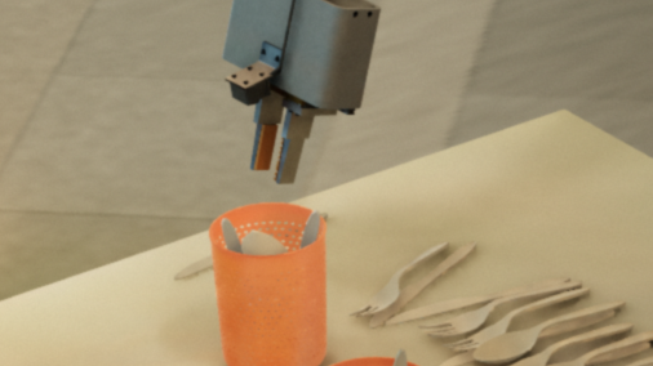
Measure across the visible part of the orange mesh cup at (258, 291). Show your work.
Real size ≈ 8.4 cm
Endpoints: (215, 291), (326, 291)
Size in pixels = 326 − 215 = 111 px
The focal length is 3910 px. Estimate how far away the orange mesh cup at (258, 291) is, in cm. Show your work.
Depth = focal length × real size / size in pixels = 3910 × 8.4 / 111 = 295.9 cm
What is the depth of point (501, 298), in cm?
303.8
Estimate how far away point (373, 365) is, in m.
2.769
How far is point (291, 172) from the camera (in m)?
3.136
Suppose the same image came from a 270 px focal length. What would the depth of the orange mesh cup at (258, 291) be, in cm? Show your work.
Depth = focal length × real size / size in pixels = 270 × 8.4 / 111 = 20.4 cm
